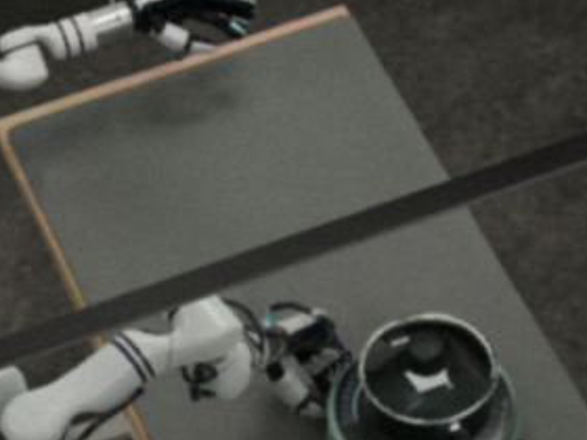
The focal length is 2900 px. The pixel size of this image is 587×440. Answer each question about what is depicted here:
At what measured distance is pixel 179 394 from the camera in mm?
4239

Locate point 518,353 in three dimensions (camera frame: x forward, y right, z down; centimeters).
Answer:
(426.3, 33.1, 19.5)

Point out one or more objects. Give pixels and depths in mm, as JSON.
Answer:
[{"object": "clear glass pot lid", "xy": [443, 353], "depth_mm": 4043}, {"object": "black pot", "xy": [447, 436], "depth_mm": 4033}]

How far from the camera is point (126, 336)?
12.116ft

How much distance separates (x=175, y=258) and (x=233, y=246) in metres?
0.092

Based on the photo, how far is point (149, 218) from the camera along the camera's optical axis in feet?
14.623

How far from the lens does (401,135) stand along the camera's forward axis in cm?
454.5

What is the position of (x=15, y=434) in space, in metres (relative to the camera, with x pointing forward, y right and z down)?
(3.630, -0.349, 0.270)

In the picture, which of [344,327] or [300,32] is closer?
[344,327]

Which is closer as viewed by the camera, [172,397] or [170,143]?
[172,397]

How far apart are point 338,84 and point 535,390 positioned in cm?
67.4

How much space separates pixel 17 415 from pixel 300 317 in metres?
0.596

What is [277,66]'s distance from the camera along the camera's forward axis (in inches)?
183.11

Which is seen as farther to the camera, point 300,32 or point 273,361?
point 300,32

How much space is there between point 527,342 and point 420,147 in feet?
1.356

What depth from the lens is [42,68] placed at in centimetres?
439.2

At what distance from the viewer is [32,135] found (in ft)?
15.021

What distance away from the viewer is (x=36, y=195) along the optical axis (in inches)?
177.04
